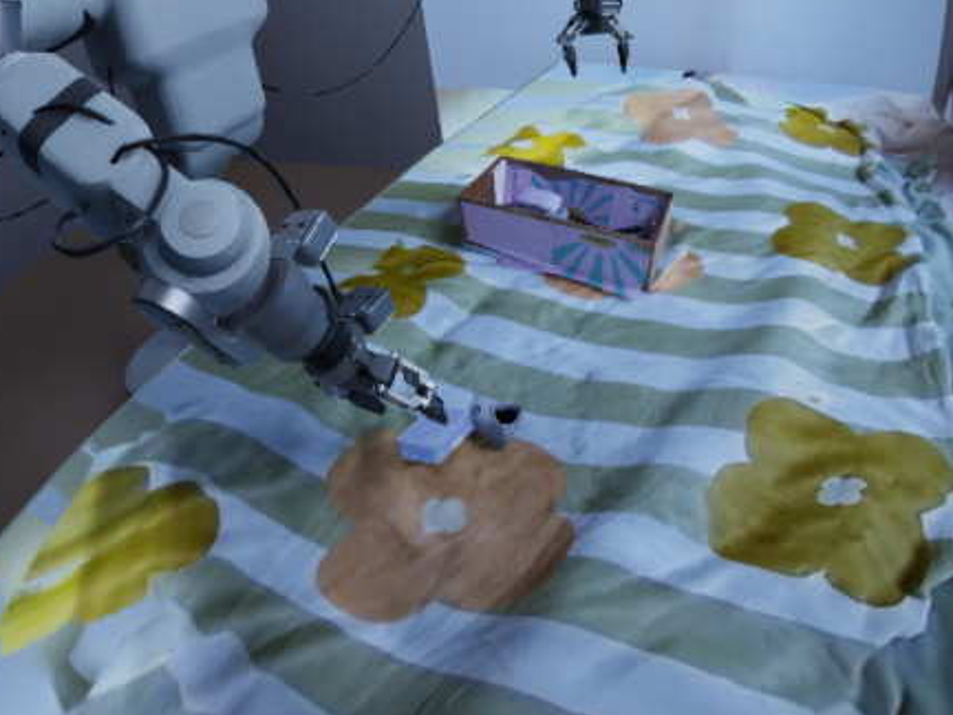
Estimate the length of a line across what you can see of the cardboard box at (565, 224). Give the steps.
Actual size ≈ 33.0 cm
Edge pixels: (456, 199), (663, 247)
Size in pixels = √((663 − 456)² + (247 − 199)²) = 212 px
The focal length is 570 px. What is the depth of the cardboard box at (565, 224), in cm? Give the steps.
Distance = focal length × actual size ÷ size in pixels = 570 × 33.0 ÷ 212 = 88.7 cm
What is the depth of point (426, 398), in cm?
50.3
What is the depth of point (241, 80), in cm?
85.5
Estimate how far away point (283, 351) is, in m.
0.417
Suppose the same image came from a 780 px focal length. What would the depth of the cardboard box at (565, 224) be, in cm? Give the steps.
Distance = focal length × actual size ÷ size in pixels = 780 × 33.0 ÷ 212 = 121.4 cm
